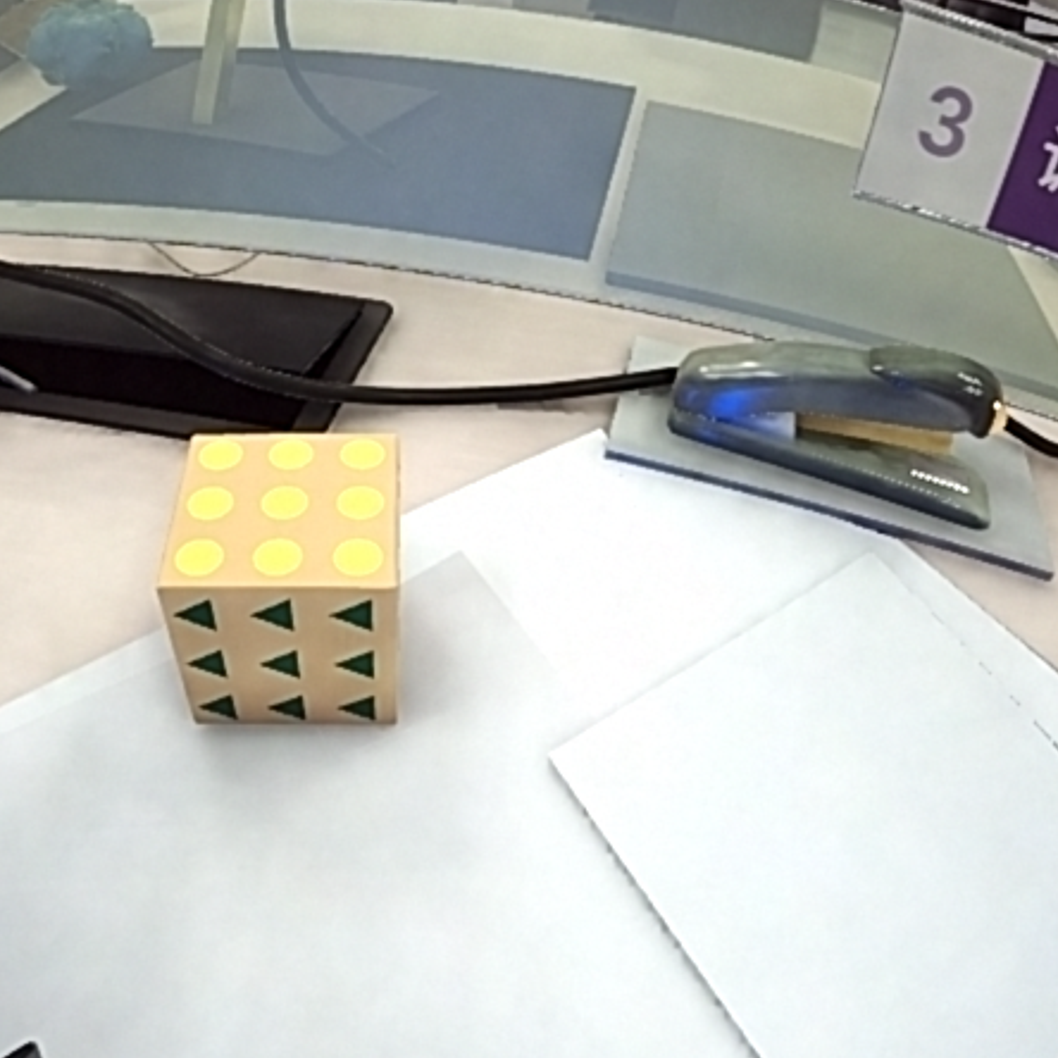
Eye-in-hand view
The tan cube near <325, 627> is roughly 2.3 in across.
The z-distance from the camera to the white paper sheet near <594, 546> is 12.2 in.
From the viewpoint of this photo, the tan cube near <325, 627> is 8.8 in away.
